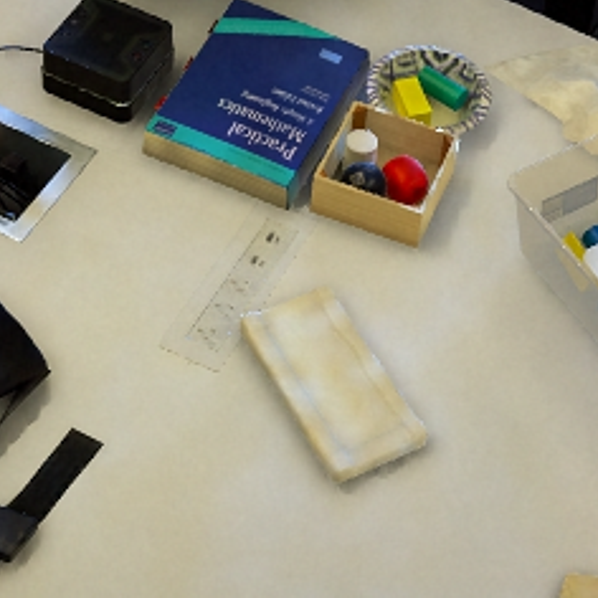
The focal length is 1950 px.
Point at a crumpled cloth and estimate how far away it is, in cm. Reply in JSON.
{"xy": [586, 102], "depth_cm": 237.9}
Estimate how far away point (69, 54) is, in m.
2.294
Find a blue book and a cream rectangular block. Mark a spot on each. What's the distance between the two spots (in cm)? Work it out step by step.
Blue book: pixel (269, 102), depth ~ 230.7 cm
Cream rectangular block: pixel (343, 401), depth ~ 205.8 cm
Gap in the image plane ~ 32.6 cm
Depth gap = 230.7 - 205.8 = 24.9 cm
Distance = sqrt(gap in the image plane**2 + depth gap**2) = sqrt(32.6**2 + 24.9**2) = 41.0 cm
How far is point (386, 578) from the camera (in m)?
1.940
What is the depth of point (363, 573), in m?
1.942
